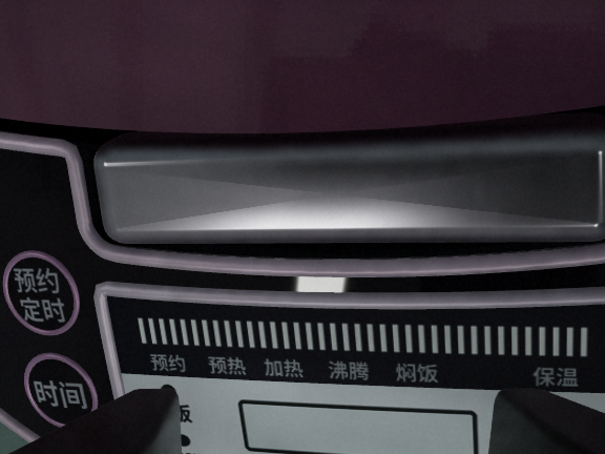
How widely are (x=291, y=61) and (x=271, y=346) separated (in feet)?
0.154

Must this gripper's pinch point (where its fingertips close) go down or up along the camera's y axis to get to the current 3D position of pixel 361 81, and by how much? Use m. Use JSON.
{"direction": "up", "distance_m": 0.039}

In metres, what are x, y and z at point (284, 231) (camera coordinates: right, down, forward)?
(-0.003, 0.001, 0.136)

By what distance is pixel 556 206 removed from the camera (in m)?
0.125

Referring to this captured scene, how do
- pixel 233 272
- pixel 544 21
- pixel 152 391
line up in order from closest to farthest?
1. pixel 152 391
2. pixel 544 21
3. pixel 233 272

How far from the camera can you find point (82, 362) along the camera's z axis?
0.514 ft

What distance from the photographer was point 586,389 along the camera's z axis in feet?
0.443

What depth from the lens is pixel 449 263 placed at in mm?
131

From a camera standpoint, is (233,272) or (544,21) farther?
(233,272)

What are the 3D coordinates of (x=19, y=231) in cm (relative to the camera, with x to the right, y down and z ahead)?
(-5.0, 0.1, 15.1)

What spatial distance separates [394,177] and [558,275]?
28 mm

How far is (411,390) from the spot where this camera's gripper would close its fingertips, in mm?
61

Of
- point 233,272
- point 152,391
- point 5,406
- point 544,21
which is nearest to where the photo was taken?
point 152,391

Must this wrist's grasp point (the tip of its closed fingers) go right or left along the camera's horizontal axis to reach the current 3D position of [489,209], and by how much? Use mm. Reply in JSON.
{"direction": "right", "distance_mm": 24}

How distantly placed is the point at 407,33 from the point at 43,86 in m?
0.059

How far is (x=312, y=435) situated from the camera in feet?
0.487

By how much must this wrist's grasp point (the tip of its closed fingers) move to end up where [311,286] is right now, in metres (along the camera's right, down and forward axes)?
(-0.002, -0.009, 0.056)

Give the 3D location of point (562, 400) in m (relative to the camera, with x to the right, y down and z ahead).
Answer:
(0.022, 0.015, 0.075)

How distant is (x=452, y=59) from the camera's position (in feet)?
0.402

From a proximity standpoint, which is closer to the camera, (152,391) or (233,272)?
(152,391)

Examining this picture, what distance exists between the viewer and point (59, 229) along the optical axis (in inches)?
5.83

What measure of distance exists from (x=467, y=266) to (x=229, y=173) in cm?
3.9

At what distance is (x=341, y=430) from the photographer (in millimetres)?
147

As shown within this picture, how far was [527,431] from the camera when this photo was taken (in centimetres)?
7.1

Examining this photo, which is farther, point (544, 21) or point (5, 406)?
point (5, 406)

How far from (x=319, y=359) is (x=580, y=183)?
4.9 cm
